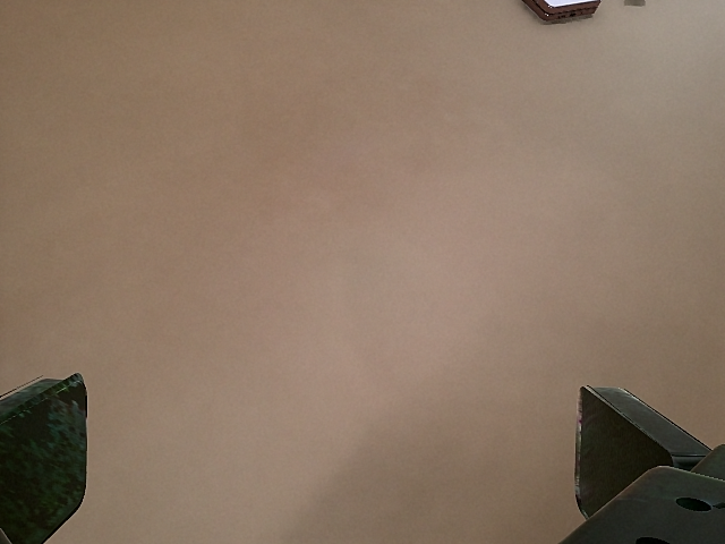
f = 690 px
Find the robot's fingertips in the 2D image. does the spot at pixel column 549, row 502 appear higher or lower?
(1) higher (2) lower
(2)
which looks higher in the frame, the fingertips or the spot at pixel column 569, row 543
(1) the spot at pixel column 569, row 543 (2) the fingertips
(2)
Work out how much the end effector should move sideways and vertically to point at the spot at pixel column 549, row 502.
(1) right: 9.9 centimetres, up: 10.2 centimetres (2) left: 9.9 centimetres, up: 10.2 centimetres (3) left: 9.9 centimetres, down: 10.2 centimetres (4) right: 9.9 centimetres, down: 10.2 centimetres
(4)
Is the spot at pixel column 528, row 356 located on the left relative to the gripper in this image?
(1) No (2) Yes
(1)
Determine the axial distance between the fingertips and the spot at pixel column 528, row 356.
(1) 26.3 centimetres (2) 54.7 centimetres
(1)
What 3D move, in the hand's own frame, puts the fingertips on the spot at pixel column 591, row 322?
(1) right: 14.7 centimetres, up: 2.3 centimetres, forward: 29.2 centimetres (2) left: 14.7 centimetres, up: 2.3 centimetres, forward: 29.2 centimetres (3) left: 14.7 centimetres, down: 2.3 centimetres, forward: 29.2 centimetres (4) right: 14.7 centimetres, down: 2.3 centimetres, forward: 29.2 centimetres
(4)
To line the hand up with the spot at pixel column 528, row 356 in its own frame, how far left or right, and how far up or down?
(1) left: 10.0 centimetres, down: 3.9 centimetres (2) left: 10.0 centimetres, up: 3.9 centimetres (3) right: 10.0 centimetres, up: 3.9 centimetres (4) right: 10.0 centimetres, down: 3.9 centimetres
(4)
